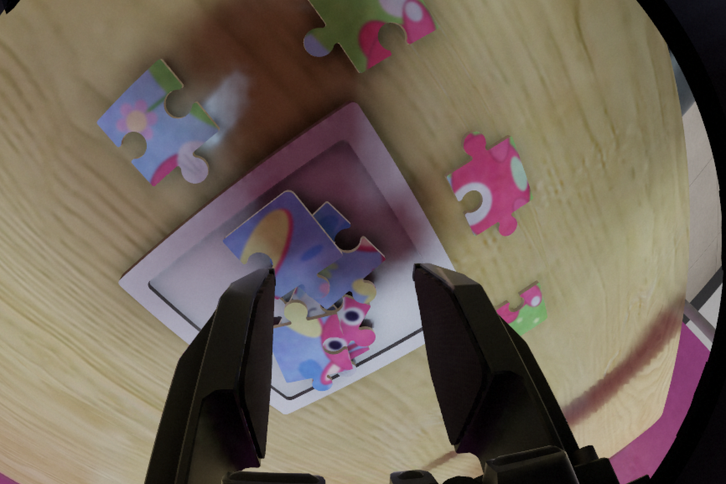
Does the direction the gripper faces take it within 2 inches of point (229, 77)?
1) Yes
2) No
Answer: 2
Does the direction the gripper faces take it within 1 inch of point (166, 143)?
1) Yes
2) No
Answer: 2
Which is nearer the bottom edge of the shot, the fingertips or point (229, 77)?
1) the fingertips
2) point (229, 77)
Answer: 1
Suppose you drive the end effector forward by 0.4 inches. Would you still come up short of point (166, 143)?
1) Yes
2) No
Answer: 1
